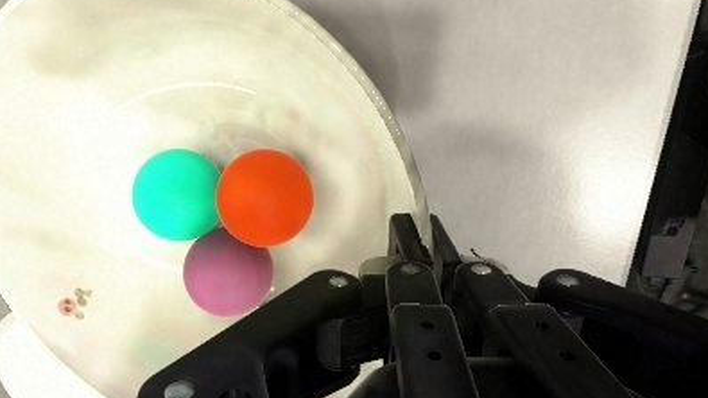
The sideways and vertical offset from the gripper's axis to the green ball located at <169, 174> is 9 centimetres to the left and 1 centimetre up.
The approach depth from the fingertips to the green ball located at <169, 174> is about 4 centimetres.
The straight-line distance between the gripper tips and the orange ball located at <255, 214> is 6 centimetres.
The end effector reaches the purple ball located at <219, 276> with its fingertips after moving 7 centimetres to the left, 3 centimetres down and 2 centimetres forward.
